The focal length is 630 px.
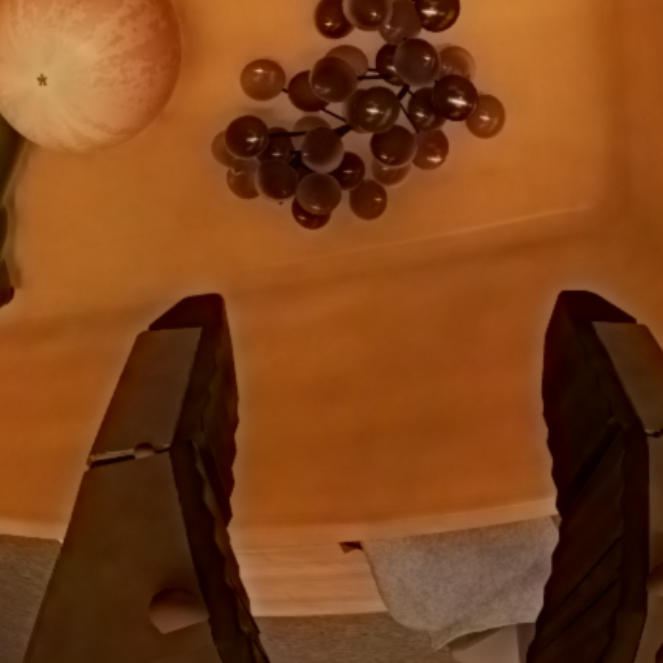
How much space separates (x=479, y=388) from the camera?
21.7cm

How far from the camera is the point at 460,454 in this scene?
20.1 cm

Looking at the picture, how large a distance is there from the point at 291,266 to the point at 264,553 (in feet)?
0.942

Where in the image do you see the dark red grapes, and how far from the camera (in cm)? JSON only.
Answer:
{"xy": [312, 180], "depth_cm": 23.0}

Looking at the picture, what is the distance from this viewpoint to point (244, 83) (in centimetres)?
21.7

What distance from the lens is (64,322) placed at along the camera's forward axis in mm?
308

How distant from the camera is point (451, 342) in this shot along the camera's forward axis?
235 mm

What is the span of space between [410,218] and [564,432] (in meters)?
0.167

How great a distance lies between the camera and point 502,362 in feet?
0.726

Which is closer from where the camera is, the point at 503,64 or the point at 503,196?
the point at 503,64

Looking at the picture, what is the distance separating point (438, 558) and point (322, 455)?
20.1cm

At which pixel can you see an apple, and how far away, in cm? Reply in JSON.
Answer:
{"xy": [97, 58], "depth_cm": 16.6}

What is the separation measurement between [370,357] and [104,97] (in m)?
0.134

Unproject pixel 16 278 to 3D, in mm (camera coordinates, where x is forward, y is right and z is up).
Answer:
(312, -170, 23)

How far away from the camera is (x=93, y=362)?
0.281m

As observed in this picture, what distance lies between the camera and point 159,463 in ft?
0.283

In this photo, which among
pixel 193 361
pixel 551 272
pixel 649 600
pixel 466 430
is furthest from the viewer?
pixel 551 272

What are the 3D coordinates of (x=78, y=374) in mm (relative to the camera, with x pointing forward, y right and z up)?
(278, -116, -23)
